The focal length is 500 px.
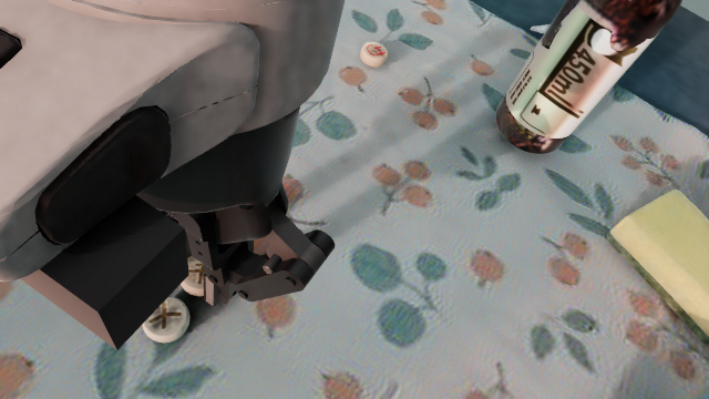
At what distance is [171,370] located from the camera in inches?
10.41

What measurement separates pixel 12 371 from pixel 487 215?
308 mm

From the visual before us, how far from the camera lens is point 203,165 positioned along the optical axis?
0.484ft

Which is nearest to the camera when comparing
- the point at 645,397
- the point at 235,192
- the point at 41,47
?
the point at 41,47

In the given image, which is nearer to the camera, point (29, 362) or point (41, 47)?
point (41, 47)

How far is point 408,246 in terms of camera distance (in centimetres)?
34.4

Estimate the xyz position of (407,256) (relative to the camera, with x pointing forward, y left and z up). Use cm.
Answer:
(33.9, -3.6, -3.9)

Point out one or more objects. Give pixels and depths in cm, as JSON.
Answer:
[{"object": "dark brown bottle", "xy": [563, 83], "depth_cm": 36.4}]

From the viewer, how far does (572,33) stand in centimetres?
34.3

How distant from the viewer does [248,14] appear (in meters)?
0.102

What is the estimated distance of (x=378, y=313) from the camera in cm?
31.1

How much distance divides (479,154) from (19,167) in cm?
36.5

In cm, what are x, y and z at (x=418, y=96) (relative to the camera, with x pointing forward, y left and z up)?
(43.5, -5.5, 8.9)

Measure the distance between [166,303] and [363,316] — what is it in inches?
4.52

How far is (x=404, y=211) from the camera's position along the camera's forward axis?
0.361m

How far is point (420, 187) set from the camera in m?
0.377

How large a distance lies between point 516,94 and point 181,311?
0.977 feet
